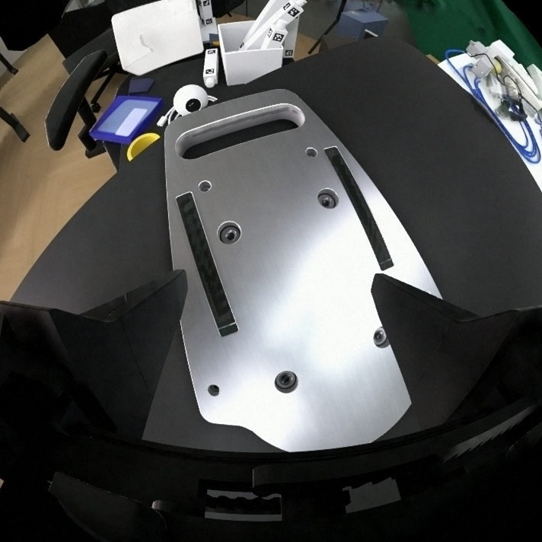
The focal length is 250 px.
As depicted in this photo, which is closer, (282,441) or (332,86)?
(282,441)

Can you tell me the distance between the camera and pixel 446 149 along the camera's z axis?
202mm

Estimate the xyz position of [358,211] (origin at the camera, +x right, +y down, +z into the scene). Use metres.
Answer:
(0.060, -0.041, 0.164)

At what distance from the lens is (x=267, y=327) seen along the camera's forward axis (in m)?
0.149

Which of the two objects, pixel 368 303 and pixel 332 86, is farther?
pixel 332 86

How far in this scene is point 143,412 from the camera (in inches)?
2.65

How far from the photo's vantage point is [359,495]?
0.151 metres

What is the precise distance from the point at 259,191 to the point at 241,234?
32mm

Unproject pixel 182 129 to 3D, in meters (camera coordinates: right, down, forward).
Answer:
(-0.068, -0.110, 0.166)

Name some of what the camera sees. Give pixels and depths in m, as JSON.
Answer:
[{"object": "blue cable coil", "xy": [478, 90], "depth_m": 0.261}]

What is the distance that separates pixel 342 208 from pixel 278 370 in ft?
0.372

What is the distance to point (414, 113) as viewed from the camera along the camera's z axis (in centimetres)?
20.7

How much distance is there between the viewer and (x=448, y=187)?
0.639ft

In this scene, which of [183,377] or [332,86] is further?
[332,86]

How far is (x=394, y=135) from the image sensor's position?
0.199 m

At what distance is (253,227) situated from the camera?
157 mm

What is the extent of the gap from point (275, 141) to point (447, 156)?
0.620ft

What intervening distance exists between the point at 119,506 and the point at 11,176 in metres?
2.000
